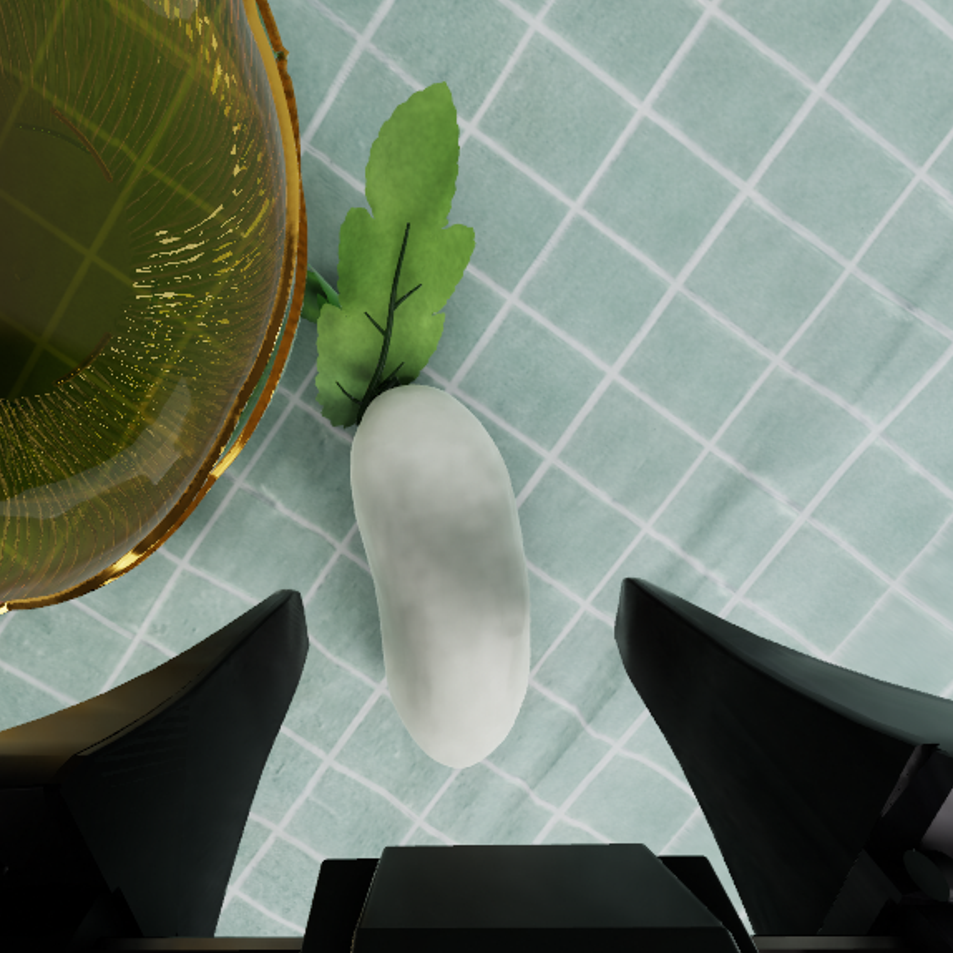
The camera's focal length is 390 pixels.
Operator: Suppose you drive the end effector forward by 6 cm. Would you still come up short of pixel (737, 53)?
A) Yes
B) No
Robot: A
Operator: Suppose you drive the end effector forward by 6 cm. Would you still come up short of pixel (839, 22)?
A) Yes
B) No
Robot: A
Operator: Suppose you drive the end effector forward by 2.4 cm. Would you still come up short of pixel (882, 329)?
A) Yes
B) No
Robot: A
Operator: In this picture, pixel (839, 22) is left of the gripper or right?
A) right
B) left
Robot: A
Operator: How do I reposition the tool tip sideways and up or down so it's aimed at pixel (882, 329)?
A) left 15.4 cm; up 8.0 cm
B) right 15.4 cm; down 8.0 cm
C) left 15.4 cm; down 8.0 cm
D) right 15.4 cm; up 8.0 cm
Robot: D
